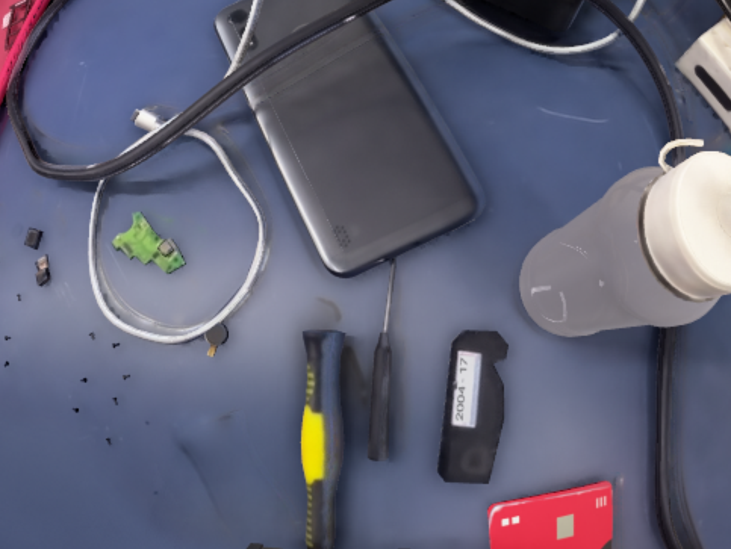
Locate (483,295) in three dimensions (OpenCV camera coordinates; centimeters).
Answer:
(4.9, 0.9, 20.1)

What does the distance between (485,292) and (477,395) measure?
0.043 m

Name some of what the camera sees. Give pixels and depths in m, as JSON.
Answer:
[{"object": "gray phone", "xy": [356, 171], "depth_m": 0.204}, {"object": "yellow black screwdriver", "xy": [314, 437], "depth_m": 0.179}, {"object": "black cable", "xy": [307, 37], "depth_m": 0.165}]

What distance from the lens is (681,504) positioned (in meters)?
0.181

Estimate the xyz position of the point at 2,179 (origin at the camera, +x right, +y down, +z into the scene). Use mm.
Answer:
(-204, -53, 220)

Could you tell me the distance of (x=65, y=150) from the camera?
0.220 metres

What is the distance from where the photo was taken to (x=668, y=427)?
17.7cm

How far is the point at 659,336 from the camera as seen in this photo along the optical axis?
0.195 meters

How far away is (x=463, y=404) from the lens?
0.621 ft

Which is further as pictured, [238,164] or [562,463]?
[238,164]

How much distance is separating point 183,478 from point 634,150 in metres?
0.259

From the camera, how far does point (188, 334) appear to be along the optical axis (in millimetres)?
199

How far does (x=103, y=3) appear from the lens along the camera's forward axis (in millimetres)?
236

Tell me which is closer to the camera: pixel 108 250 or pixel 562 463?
pixel 562 463

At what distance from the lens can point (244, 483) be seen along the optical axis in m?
0.192

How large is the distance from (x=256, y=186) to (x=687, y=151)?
214 mm

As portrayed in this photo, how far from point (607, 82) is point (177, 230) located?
0.222 metres
